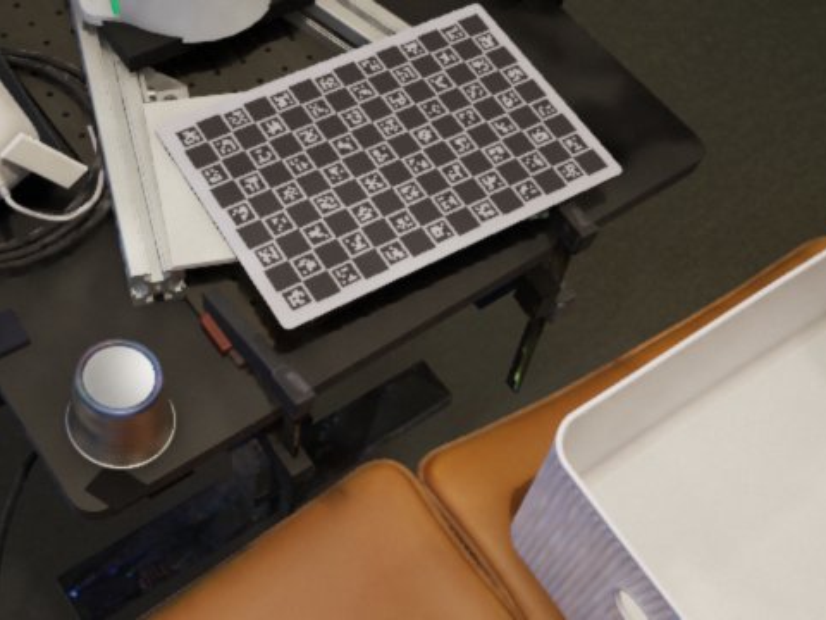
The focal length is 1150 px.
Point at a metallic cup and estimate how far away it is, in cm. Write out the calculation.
Location: (126, 384)
Edges: (120, 339), (120, 470)
Span in pixels = 470 − 339 = 131 px
Actual span ≈ 9.1 cm
Distance from the camera = focal length × actual span / span in pixels = 1150 × 9.1 / 131 = 79.9 cm
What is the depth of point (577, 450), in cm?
74.8
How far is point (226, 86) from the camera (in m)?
0.947
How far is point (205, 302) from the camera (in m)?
0.818
